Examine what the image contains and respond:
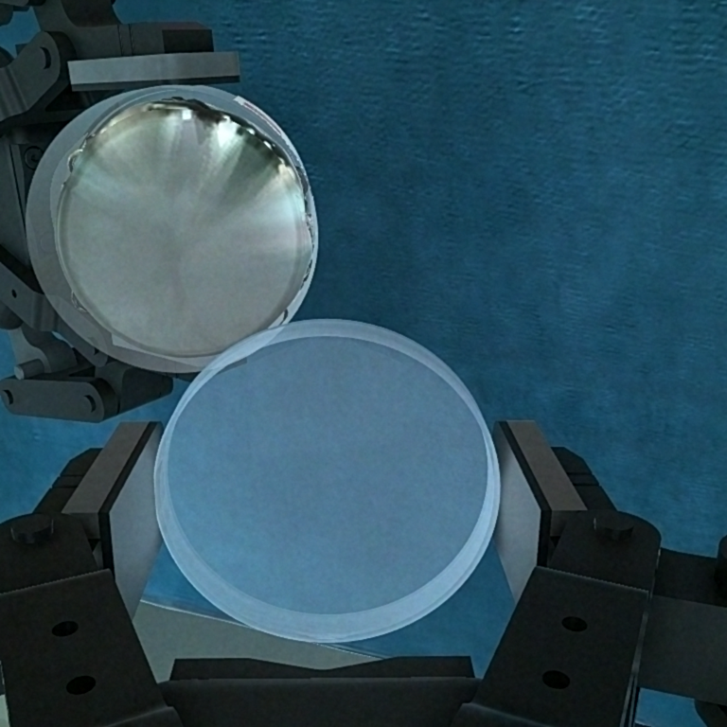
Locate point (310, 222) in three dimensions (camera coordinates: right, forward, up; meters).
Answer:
(-0.011, 0.174, 0.029)

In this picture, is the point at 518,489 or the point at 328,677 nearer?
the point at 328,677

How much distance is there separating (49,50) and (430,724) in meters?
0.180

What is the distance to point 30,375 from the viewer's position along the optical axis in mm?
259

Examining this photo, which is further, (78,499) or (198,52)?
(198,52)

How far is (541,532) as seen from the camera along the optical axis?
119mm

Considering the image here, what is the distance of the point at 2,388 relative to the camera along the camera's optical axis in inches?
10.53

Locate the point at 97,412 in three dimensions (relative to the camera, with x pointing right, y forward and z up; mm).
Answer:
(-73, 234, -13)

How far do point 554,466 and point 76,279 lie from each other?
0.102m

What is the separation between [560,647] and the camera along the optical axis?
80mm

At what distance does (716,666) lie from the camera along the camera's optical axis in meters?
0.106

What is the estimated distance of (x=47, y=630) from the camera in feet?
0.266

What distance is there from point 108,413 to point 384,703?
17.0 centimetres

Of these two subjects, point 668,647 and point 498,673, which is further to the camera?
point 668,647

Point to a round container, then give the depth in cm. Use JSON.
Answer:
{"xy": [221, 227], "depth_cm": 17.1}

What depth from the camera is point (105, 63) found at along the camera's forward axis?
189 millimetres

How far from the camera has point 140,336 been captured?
0.177 m

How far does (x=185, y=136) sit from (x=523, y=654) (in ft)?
0.400
